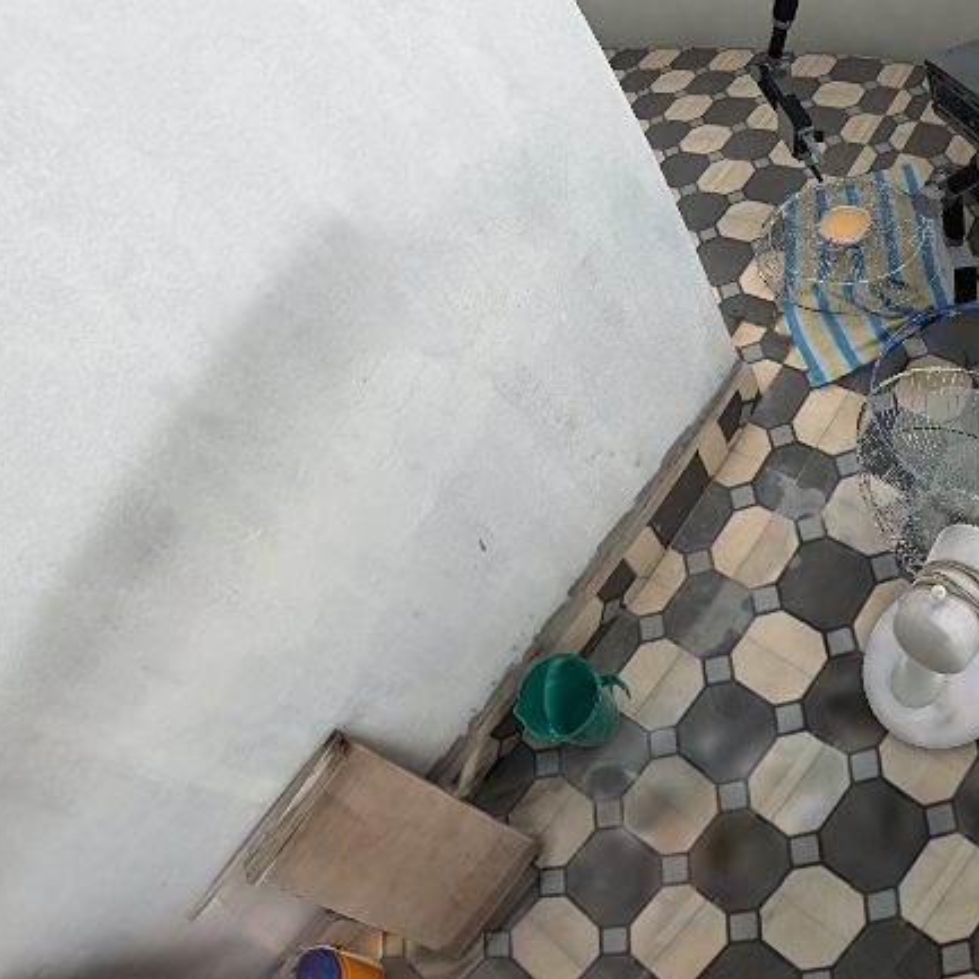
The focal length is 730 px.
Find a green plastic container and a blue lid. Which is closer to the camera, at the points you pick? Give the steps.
Green plastic container: pixel (575, 713), depth ≈ 124.5 cm
Blue lid: pixel (322, 968), depth ≈ 108.0 cm
Comparison: 108.0 < 124.5
Closer to the camera: blue lid
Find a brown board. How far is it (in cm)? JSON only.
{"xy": [412, 873], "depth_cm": 106.3}
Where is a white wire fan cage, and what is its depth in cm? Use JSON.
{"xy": [848, 215], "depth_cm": 130.9}
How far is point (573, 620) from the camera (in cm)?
122.3
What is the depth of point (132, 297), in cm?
58.5
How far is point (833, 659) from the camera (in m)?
1.046
